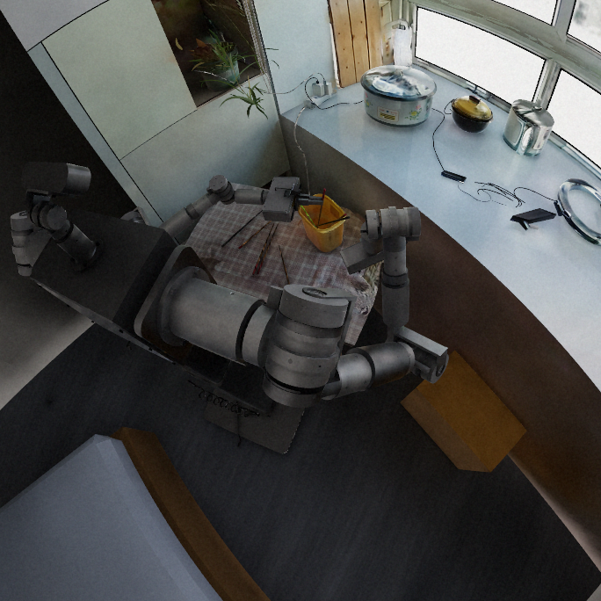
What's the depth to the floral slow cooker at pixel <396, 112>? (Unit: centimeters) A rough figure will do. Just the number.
106
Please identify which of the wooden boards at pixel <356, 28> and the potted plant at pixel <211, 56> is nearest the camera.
potted plant
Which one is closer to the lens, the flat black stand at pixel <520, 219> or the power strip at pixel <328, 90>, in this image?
flat black stand
